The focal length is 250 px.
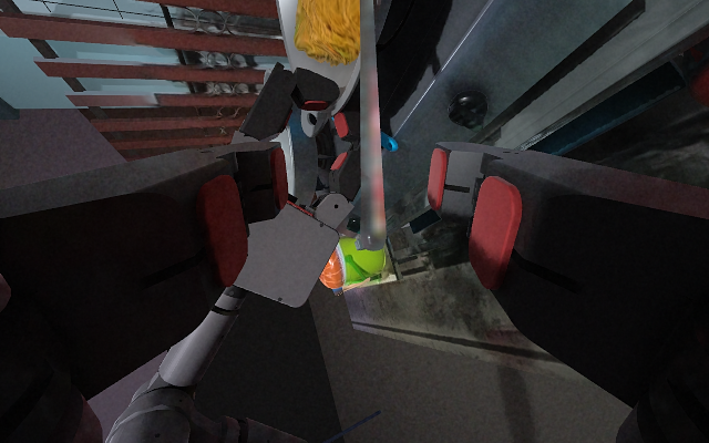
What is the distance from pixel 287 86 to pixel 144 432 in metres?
0.37

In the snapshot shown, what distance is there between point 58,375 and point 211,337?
288 millimetres

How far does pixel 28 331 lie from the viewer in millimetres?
36

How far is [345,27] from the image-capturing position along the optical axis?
31.8 centimetres

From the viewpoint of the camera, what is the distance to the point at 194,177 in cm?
6.9

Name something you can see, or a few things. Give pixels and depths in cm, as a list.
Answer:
- metal spatula (369, 98): 16.1 cm
- stove knob (471, 114): 29.2 cm

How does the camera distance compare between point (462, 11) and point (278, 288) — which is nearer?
point (462, 11)

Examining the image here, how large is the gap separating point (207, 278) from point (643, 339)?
10.1 cm

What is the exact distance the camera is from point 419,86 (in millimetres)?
308

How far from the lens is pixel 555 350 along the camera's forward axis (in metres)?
0.06

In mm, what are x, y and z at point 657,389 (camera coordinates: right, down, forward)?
(48, 27, 39)

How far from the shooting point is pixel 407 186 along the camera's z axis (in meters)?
0.48

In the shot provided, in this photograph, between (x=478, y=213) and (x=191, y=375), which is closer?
(x=478, y=213)

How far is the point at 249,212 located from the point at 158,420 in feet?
0.84

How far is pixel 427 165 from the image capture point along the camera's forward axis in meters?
0.42

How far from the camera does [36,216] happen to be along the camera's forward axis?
0.136 ft

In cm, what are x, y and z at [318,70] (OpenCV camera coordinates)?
(-6.2, -26.1, 42.9)

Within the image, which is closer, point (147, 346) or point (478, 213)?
point (147, 346)
